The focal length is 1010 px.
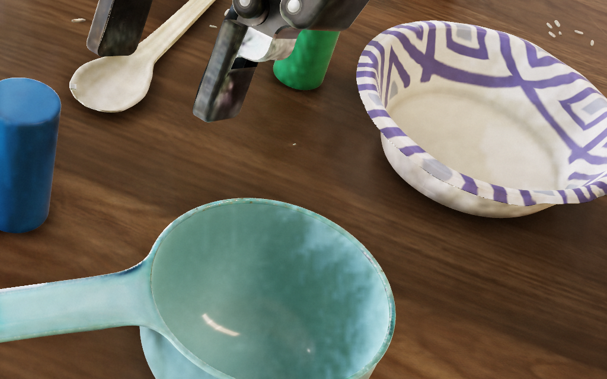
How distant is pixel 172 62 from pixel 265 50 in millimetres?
212

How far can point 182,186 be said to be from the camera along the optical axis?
0.469m

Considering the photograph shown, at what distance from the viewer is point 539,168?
548 millimetres

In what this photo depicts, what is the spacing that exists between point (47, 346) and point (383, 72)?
0.775ft

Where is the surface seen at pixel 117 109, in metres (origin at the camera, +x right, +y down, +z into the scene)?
(-0.090, -0.039, 0.488)

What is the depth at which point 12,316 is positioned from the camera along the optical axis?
1.078 feet

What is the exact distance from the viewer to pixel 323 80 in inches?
22.03

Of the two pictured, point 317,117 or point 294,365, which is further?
point 317,117

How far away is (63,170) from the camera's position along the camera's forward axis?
0.457 meters

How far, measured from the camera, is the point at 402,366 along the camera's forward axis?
1.387 feet

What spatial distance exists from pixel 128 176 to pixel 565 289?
0.214m

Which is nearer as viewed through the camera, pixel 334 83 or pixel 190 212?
pixel 190 212

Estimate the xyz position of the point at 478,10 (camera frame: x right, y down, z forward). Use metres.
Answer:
(0.115, -0.118, 0.662)

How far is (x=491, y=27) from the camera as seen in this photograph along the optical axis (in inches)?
25.58

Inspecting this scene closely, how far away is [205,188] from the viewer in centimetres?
47.2

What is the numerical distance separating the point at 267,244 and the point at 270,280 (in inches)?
0.65
